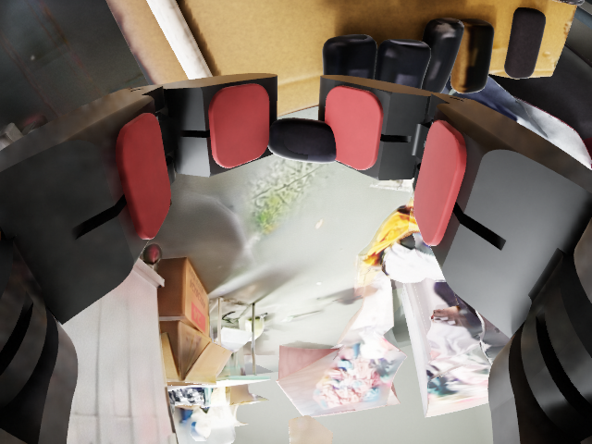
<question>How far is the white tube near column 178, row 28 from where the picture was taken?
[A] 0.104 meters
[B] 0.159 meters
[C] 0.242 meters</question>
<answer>B</answer>
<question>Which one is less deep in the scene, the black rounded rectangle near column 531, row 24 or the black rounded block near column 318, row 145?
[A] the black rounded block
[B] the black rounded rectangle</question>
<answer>A</answer>
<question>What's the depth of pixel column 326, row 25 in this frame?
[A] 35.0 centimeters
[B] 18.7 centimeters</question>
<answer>B</answer>
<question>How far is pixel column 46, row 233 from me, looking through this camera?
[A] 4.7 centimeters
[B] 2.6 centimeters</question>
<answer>A</answer>
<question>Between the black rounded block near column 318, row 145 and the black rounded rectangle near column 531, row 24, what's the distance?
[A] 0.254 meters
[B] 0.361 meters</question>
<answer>A</answer>
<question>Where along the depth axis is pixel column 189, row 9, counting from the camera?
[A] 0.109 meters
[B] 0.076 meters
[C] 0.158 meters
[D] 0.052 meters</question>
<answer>C</answer>
